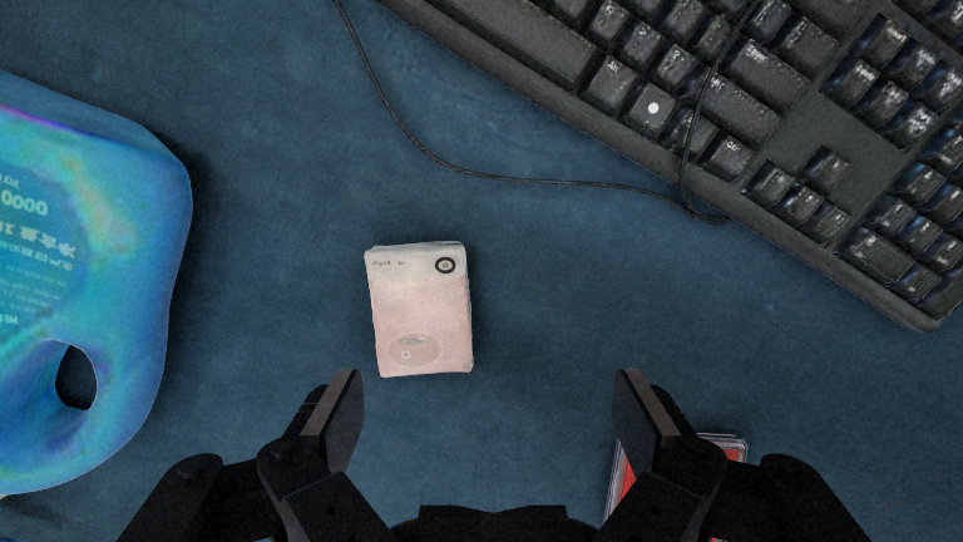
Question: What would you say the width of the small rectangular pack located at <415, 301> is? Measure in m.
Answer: A grasp on the small rectangular pack located at <415, 301> requires a jaw opening of about 0.054 meters.

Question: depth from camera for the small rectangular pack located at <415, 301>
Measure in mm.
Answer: The distance from the camera to the small rectangular pack located at <415, 301> is 250 millimeters.

